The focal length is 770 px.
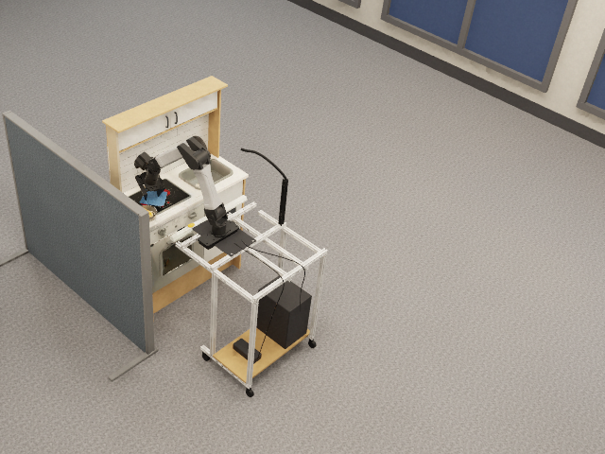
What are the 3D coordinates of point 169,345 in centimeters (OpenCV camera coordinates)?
(-65.3, 58.3, 380.2)

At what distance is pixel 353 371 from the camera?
149.04 inches

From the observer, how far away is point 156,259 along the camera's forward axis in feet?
11.991

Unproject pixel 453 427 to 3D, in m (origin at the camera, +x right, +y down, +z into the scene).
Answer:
(0.698, 0.930, 3.580)

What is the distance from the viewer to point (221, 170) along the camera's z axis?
393.3 cm

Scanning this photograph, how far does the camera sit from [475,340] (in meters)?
4.025

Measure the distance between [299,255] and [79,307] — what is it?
4.048 feet

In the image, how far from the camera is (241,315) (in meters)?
4.004

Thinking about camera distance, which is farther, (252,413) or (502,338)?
(502,338)

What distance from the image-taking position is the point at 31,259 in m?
4.177

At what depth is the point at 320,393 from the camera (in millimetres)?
3660

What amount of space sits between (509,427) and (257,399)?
3.876 feet

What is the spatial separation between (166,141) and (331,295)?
3.989 feet

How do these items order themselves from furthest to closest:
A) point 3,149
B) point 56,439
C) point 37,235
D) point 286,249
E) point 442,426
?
point 3,149, point 286,249, point 37,235, point 442,426, point 56,439

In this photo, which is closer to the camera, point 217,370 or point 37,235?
point 217,370

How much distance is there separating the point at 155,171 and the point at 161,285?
621 mm

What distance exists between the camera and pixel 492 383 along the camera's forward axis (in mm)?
3808

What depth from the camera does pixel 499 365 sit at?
3904mm

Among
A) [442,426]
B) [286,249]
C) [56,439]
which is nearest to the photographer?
[56,439]

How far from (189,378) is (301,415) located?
0.558 meters

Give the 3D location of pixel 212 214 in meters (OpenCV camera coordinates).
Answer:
(-0.394, -0.056, 3.371)

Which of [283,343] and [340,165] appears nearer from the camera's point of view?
[283,343]

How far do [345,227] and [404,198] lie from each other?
51.7cm
